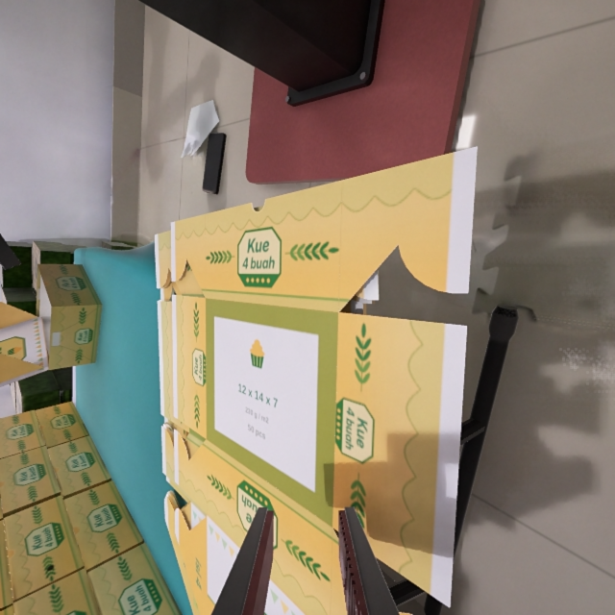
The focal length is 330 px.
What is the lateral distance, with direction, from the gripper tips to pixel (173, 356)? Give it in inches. Left 5.1 inches.
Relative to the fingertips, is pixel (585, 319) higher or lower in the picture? Higher.
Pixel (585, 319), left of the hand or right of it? Right.
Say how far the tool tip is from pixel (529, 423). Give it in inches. About 15.5 inches.
